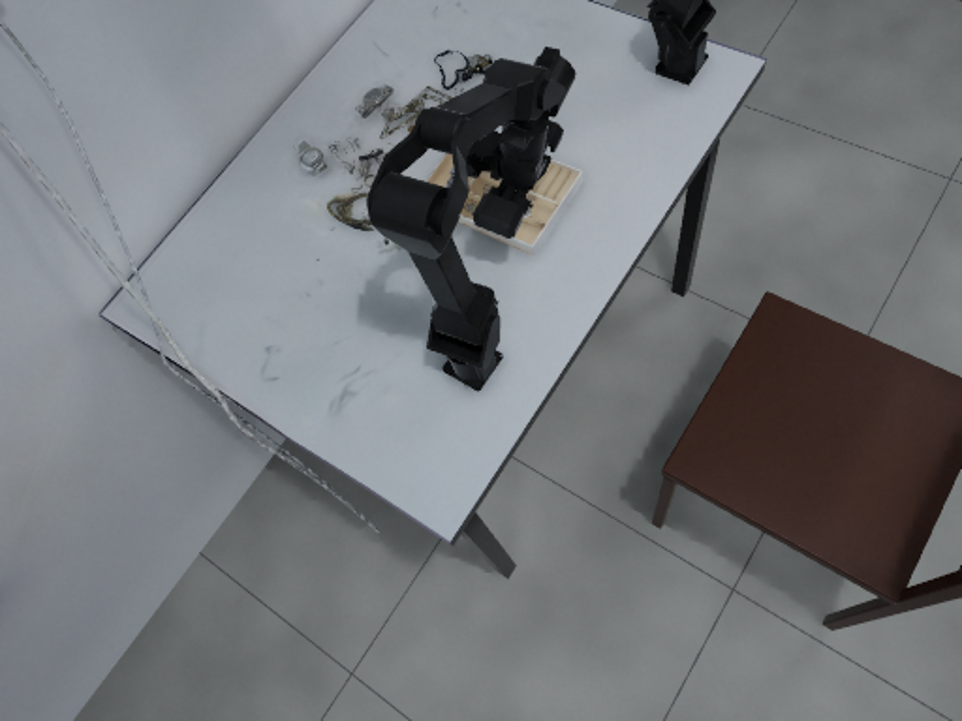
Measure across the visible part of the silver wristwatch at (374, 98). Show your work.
True span ≈ 8.1 cm
Edge pixels: (357, 116), (388, 84)
Span in the image = √((388 − 357)² + (116 − 84)²) = 45 px
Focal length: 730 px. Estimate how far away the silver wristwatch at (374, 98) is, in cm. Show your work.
Distance from the camera = focal length × true span ÷ span in the image = 730 × 8.1 ÷ 45 = 131.4 cm
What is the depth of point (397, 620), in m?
1.650
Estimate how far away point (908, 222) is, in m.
1.845
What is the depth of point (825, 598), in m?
1.531
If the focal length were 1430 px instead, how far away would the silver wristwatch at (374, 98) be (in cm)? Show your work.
Distance from the camera = focal length × true span ÷ span in the image = 1430 × 8.1 ÷ 45 = 257.4 cm
